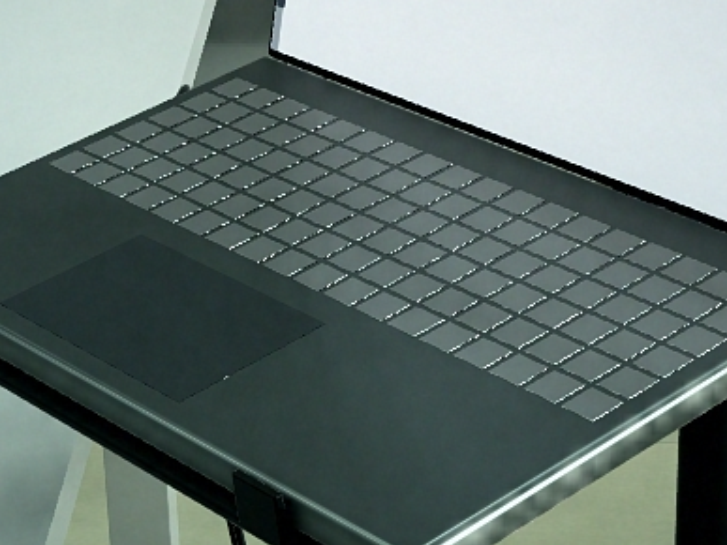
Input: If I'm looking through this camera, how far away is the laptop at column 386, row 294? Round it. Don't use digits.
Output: Thirty-nine inches
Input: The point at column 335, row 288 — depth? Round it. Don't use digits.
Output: Thirty-nine inches
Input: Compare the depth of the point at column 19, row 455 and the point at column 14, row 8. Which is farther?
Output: The point at column 14, row 8
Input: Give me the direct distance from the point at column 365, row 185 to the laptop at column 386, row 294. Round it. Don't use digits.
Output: Four inches
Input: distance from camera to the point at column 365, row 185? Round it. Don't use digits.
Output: Forty-two inches
